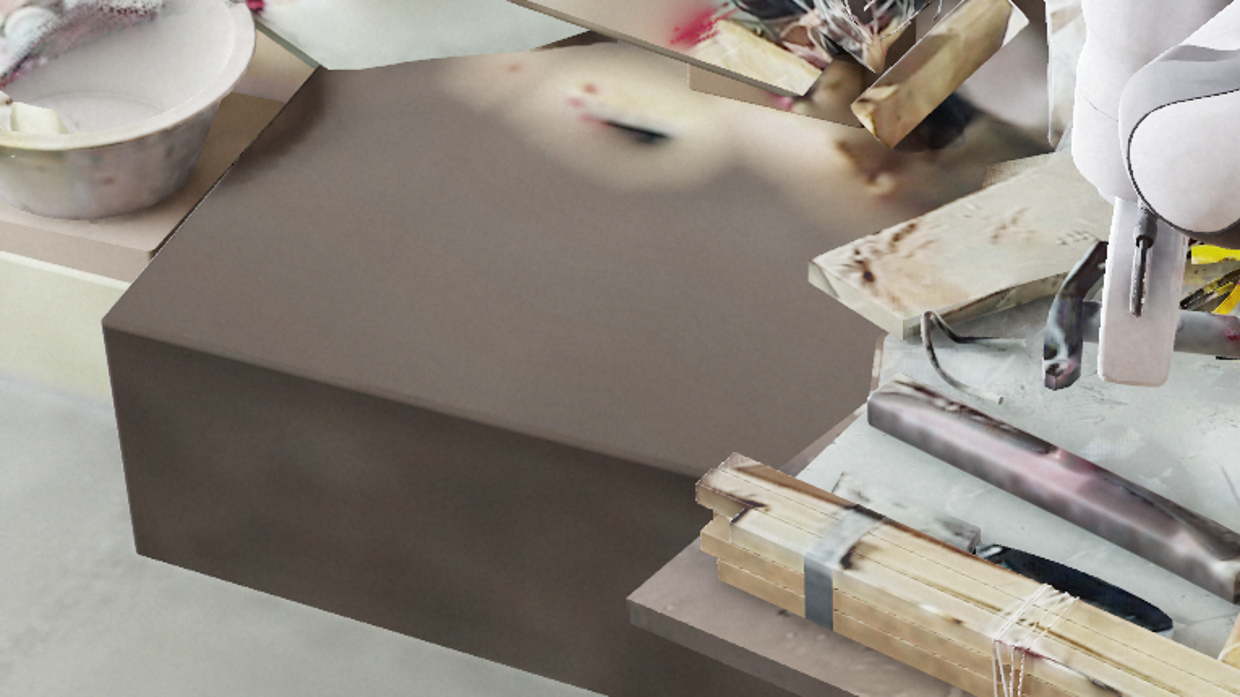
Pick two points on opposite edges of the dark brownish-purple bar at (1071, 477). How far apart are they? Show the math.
True span ≈ 3.4 cm
Endpoints: (1053, 515), (1082, 457)
Apparent span = √((1082 - 1053)² + (515 - 457)²) = 65 px
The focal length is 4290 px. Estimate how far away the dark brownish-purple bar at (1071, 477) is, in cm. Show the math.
Depth = focal length · true span / apparent span = 4290 · 3.4 / 65 = 224.4 cm
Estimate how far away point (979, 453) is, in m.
2.217
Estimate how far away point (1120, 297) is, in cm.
211.0
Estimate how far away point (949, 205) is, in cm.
238.7
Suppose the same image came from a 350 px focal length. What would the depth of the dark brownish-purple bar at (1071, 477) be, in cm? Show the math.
Depth = focal length · true span / apparent span = 350 · 3.4 / 65 = 18.3 cm
